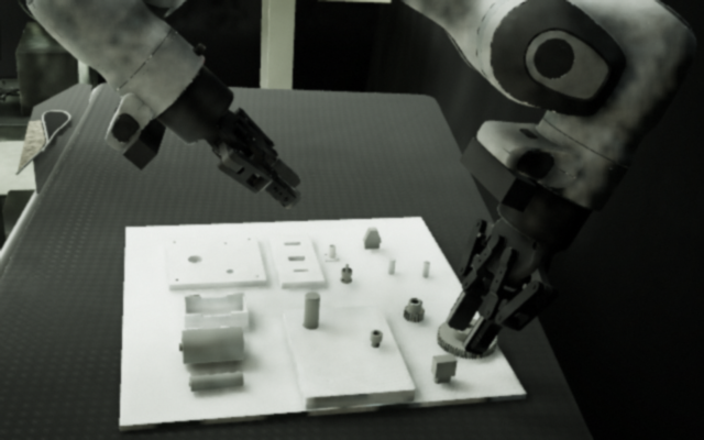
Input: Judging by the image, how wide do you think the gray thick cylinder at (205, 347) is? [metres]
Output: Best guess: 0.032 m.
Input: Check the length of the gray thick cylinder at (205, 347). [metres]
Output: Somewhere around 0.063 m.
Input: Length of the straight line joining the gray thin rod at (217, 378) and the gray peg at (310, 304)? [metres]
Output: Straight line: 0.127 m.
